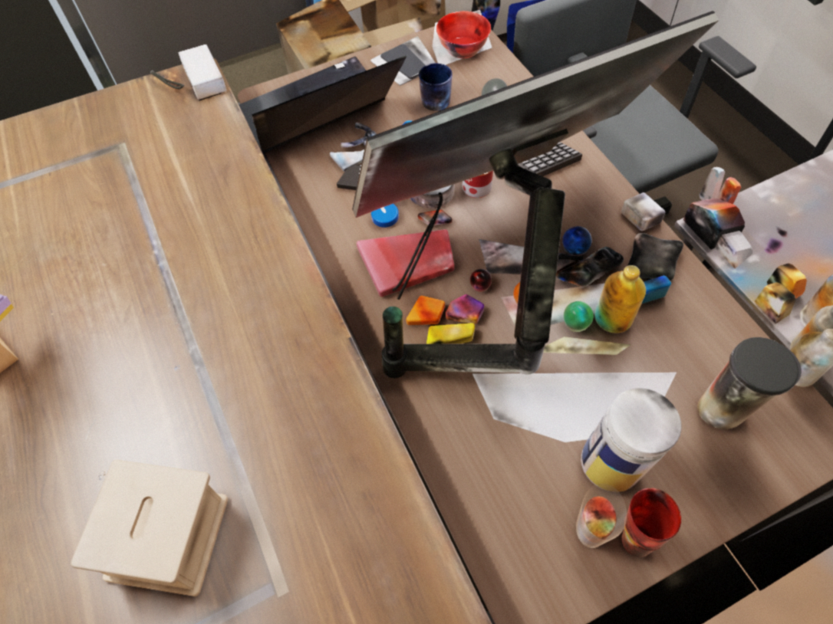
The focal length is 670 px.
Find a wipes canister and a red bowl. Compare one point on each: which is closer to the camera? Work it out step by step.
Wipes canister: at (618, 436), depth ≈ 100.2 cm
Red bowl: at (464, 41), depth ≈ 185.7 cm
Depths: 100.2 < 185.7
Answer: wipes canister
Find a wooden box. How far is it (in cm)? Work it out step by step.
Location: (130, 537)
Edges: (92, 507), (214, 544)
Size in pixels = √((214 − 92)² + (544 − 507)²) = 127 px
Physical size ≈ 18.4 cm
Distance = focal length × physical size / size in pixels = 670 × 18.4 / 127 = 97.1 cm
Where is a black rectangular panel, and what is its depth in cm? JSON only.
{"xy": [293, 114], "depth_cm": 153.4}
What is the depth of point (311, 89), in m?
1.755
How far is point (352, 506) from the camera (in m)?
1.046
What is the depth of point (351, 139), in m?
1.666
